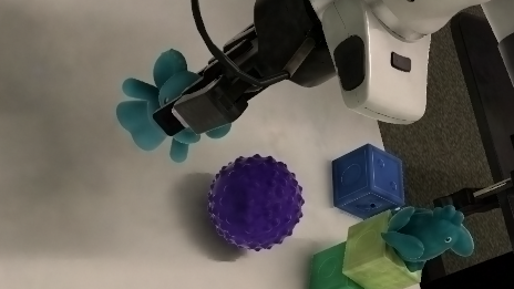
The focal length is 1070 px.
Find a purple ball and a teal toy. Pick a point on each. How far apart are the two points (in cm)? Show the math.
Purple ball: at (267, 202), depth ≈ 92.3 cm
Teal toy: at (444, 227), depth ≈ 95.9 cm
Gap in the image plane ≈ 15.7 cm
Depth gap = 95.9 − 92.3 = 3.6 cm
Straight-line distance = √(gap in the image plane² + depth gap²) = √(15.7² + 3.6²) = 16.1 cm
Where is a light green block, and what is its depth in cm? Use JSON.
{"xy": [380, 280], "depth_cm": 101.4}
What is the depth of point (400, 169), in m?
1.133
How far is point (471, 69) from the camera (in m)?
1.205
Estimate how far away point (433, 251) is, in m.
0.974
